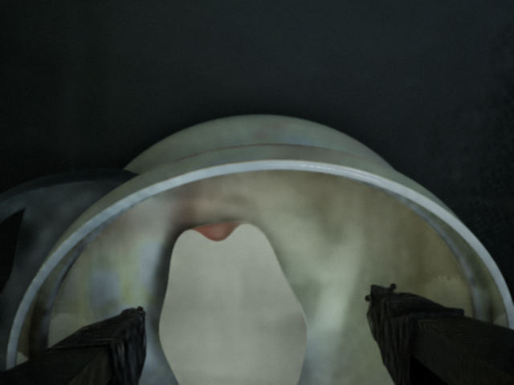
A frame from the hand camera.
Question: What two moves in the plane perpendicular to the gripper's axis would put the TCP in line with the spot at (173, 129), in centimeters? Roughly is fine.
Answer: 2 centimeters left; 4 centimeters up

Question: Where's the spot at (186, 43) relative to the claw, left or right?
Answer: left

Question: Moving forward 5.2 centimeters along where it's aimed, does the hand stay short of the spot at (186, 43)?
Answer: no

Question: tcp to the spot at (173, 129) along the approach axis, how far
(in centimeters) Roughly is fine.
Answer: 3 centimeters

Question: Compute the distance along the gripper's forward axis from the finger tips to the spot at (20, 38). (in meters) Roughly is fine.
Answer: 0.03 meters

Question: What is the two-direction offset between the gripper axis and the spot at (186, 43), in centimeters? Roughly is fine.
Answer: 2 centimeters left; 7 centimeters up

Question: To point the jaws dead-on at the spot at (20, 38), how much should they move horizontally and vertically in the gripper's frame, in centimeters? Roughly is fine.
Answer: 6 centimeters left; 7 centimeters up

